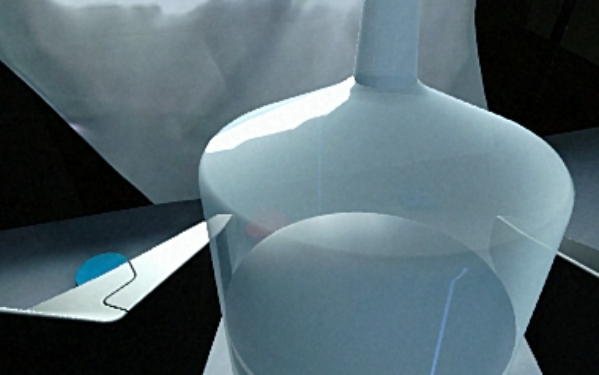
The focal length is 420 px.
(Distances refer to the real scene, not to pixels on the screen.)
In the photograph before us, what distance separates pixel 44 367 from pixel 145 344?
21 mm

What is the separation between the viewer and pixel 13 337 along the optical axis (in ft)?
0.135

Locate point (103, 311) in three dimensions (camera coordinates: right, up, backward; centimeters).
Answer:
(-2.8, -1.8, -6.0)

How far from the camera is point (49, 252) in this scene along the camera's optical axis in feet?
1.670

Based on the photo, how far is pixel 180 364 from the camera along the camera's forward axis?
7.7 cm

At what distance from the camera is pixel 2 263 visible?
1.631 ft

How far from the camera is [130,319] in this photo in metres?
0.061

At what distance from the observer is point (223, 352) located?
0.400m

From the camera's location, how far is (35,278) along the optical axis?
1.571 feet

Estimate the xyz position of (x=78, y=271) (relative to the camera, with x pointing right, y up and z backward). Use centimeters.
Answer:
(-24.0, -9.3, -46.6)

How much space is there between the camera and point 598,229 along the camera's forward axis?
1.700ft

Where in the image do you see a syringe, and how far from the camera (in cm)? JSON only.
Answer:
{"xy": [412, 306], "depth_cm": 5.4}
